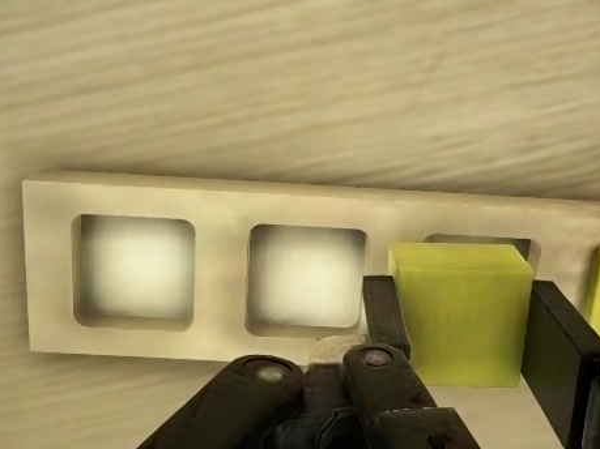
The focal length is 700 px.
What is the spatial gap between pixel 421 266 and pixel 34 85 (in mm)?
126

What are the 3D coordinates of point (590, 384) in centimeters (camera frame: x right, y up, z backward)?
(5.4, -3.0, -13.1)

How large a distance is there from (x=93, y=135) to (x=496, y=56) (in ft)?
0.397

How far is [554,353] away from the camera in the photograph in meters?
0.142

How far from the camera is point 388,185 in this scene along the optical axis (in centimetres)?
21.2

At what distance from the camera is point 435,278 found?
155 mm

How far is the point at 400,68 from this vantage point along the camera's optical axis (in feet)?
0.661

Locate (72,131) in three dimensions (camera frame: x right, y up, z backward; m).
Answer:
(-0.068, 0.028, -0.207)

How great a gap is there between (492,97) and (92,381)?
0.157 meters

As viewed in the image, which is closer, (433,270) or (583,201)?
(433,270)

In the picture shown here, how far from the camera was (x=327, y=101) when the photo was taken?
0.204 m

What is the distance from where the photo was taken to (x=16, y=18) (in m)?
0.197

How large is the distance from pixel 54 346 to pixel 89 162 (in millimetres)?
57

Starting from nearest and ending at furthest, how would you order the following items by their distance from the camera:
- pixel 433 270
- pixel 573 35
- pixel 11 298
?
pixel 433 270
pixel 573 35
pixel 11 298

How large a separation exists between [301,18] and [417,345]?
98 mm

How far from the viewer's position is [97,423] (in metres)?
0.238

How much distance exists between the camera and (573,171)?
211mm

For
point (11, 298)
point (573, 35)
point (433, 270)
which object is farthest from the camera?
point (11, 298)

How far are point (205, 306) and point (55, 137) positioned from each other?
6.7 cm

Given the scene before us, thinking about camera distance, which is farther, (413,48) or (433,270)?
(413,48)

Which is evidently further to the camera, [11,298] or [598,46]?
[11,298]

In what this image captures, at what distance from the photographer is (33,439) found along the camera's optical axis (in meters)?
0.240

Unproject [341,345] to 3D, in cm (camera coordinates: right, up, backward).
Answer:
(0.8, -2.3, -13.6)
